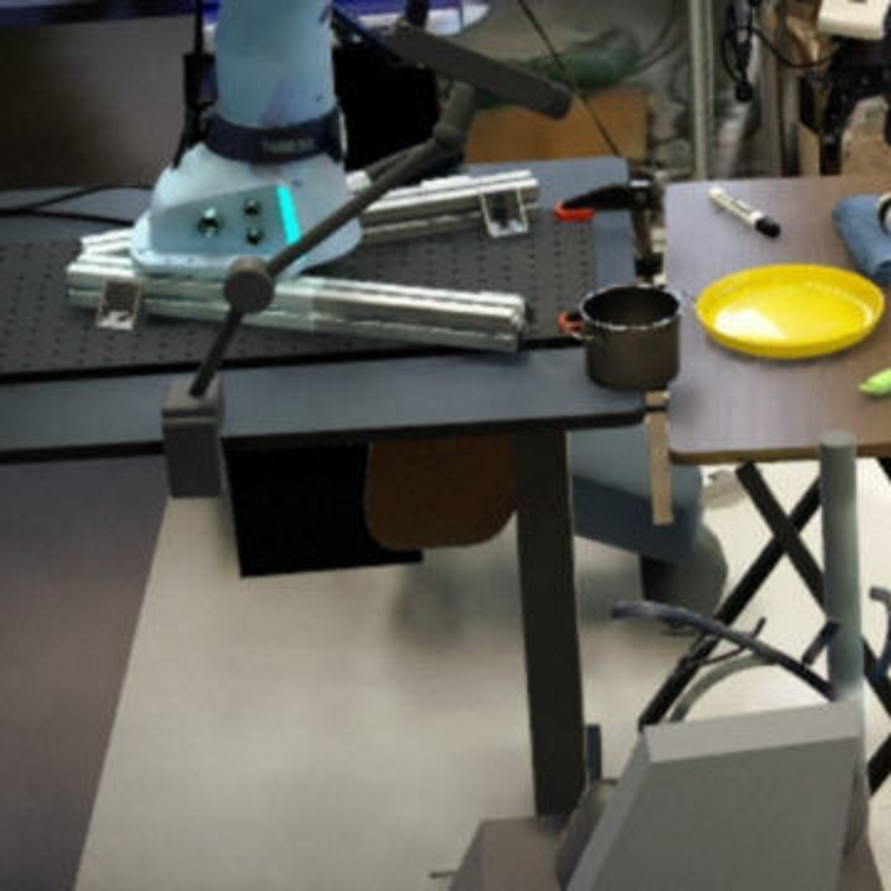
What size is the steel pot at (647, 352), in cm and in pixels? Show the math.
Real span: about 9.2 cm
Opposite edges: (584, 337), (680, 337)
Span in pixels = 680 - 584 = 96 px
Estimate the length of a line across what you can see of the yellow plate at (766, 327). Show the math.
Real span: about 17.9 cm
Opposite edges: (697, 311), (880, 311)
Span in pixels = 880 - 697 = 183 px
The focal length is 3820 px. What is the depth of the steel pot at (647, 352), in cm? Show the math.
Depth = focal length * real span / span in pixels = 3820 * 9.2 / 96 = 366.1 cm
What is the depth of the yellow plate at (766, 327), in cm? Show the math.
Depth = focal length * real span / span in pixels = 3820 * 17.9 / 183 = 373.7 cm
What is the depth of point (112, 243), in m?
3.757
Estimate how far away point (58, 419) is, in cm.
354.6
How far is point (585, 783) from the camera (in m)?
3.997
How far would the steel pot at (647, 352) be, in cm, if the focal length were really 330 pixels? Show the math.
Depth = focal length * real span / span in pixels = 330 * 9.2 / 96 = 31.6 cm
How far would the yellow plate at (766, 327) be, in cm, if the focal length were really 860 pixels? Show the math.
Depth = focal length * real span / span in pixels = 860 * 17.9 / 183 = 84.1 cm
